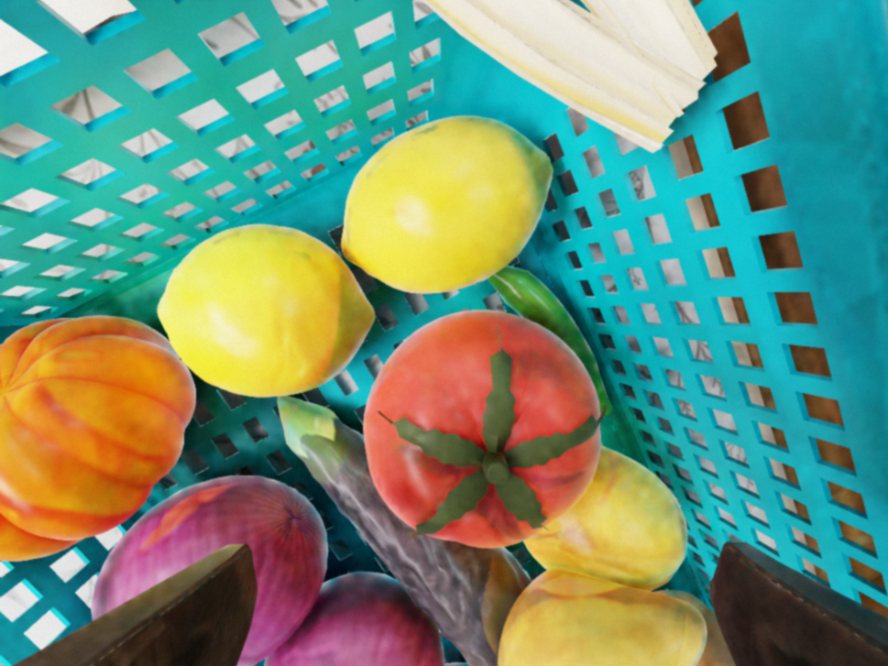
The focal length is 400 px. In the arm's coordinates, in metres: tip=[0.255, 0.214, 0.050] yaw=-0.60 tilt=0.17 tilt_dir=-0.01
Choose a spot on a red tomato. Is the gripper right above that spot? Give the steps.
Red tomato: at (470, 407)
Spot straight below the gripper: (467, 493)
Offset right in the image ≈ 0.001 m
Offset up in the image ≈ 0.021 m
Image right, in the arm's axes = (cos(yaw), sin(yaw)) = (cos(-0.60), sin(-0.60)) = (0.825, -0.565)
Image up, in the arm's axes = (-sin(yaw), cos(yaw)) = (0.565, 0.825)
Move = offset right * image right + offset up * image up = 0.001 * (0.825, -0.565) + 0.021 * (0.565, 0.825) = (0.013, 0.017) m
Target = tip + move = (0.255, 0.214) + (0.013, 0.017) = (0.268, 0.231) m
Distance to move = sqrt(0.013^2 + 0.017^2) = 0.021 m
Lined up (within 0.02 m)? 0.021 >= 0.02, so no
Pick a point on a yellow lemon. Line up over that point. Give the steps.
Yellow lemon: at (237, 299)
Spot straight below the gripper: (467, 493)
Offset right in the image ≈ -0.058 m
Offset up in the image ≈ 0.048 m
Image right, in the arm's axes = (cos(yaw), sin(yaw)) = (cos(-0.60), sin(-0.60)) = (0.825, -0.565)
Image up, in the arm's axes = (-sin(yaw), cos(yaw)) = (0.565, 0.825)
Move = offset right * image right + offset up * image up = -0.058 * (0.825, -0.565) + 0.048 * (0.565, 0.825) = (-0.021, 0.072) m
Target = tip + move = (0.255, 0.214) + (-0.021, 0.072) = (0.234, 0.286) m
Distance to move = sqrt((-0.021)^2 + 0.072^2) = 0.075 m
Lined up before moving (within 0.02 m)? 0.075 >= 0.02, so no
